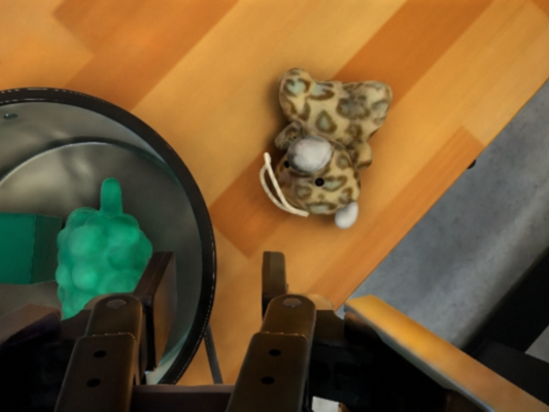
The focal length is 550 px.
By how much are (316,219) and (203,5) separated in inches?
4.59

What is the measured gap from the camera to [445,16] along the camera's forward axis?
26.7 cm

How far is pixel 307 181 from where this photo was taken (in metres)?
0.230

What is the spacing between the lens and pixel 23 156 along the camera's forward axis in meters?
0.253

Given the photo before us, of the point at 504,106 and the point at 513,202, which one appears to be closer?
the point at 504,106

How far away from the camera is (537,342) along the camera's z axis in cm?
82.4

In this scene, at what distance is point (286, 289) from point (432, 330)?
728mm

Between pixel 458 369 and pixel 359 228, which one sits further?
pixel 359 228

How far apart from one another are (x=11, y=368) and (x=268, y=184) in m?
0.152

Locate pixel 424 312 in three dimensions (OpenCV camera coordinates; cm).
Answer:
(22.5, 16.0, 82.4)

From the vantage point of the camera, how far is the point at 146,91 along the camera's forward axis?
0.856 ft

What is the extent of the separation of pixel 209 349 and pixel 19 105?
0.370 feet

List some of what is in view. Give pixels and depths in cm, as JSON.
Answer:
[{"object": "green cube", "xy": [27, 246], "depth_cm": 22.3}]

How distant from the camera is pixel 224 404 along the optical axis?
100 mm

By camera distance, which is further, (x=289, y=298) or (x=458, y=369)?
(x=289, y=298)

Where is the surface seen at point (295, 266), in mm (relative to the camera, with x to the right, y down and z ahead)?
(10, 28, 256)

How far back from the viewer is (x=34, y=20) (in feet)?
0.860

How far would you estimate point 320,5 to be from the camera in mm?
266
